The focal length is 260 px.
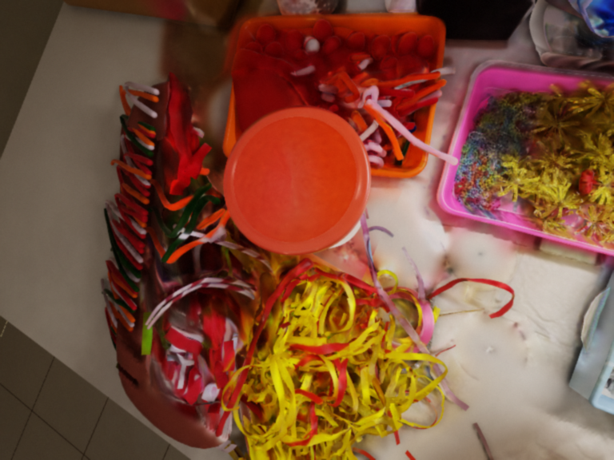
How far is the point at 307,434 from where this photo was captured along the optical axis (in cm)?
22.6

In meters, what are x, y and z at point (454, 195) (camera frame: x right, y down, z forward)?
(0.172, -0.041, 0.300)

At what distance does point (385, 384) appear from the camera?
0.272 m

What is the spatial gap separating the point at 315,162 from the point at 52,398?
1.975m

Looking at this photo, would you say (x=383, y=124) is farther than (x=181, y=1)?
No

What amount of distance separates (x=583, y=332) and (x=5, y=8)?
1869 mm

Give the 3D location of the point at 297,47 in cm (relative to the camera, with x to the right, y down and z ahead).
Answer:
(-1.3, -23.8, 33.5)

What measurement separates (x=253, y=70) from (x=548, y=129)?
353 mm

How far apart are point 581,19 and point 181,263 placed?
47.0 cm

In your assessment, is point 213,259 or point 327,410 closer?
point 327,410

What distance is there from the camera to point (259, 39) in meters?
0.342

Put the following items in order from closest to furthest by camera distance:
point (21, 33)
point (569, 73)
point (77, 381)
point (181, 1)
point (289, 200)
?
point (289, 200) → point (569, 73) → point (181, 1) → point (21, 33) → point (77, 381)

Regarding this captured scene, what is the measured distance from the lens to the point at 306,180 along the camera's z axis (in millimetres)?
170

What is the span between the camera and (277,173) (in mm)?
174

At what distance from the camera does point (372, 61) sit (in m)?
0.320

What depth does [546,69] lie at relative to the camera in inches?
10.59

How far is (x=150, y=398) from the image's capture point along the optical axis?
26.9 centimetres
